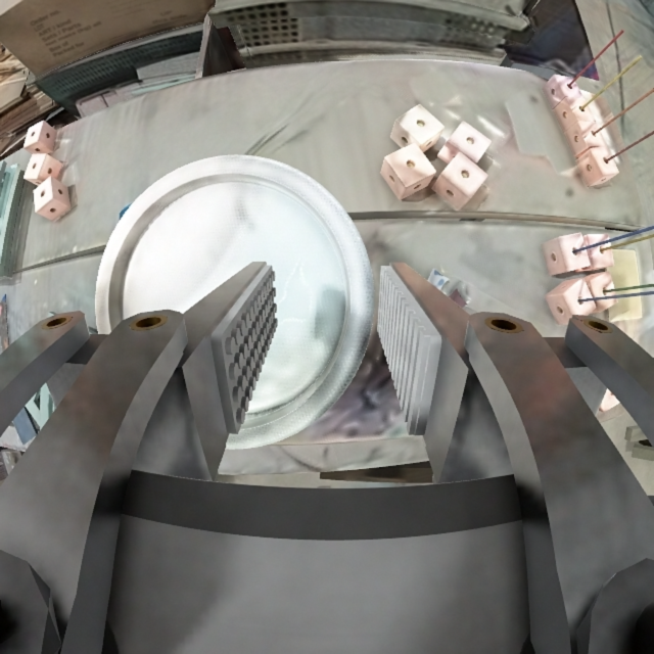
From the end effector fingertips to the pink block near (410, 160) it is 18.2 centimeters.
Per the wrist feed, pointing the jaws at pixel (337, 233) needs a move up.
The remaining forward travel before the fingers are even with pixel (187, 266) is 4.2 centimeters.
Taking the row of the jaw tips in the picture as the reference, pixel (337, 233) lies above it.
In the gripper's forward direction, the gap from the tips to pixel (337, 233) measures 3.9 centimeters.
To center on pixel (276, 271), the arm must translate left.
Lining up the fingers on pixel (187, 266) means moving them 6.4 centimeters to the left and 0.3 centimeters up.
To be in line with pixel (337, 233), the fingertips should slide 0.4 centimeters to the right.
